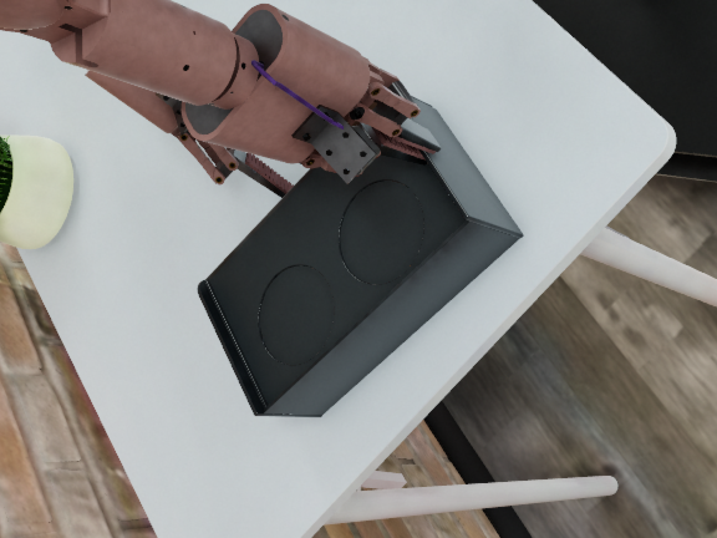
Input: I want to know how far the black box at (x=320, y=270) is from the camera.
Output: The camera is separated from the black box at (x=320, y=270) by 76 centimetres.
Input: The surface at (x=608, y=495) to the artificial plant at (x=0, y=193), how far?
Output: As the crow flies, the surface at (x=608, y=495) to the artificial plant at (x=0, y=193) is 94 centimetres.
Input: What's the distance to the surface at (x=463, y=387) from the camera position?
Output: The surface at (x=463, y=387) appears at a camera distance of 162 centimetres.
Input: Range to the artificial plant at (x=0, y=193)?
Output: In this image, the depth of the artificial plant at (x=0, y=193) is roughly 106 centimetres.
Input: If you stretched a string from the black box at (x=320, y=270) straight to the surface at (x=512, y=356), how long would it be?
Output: As the crow flies, the black box at (x=320, y=270) to the surface at (x=512, y=356) is 87 centimetres.
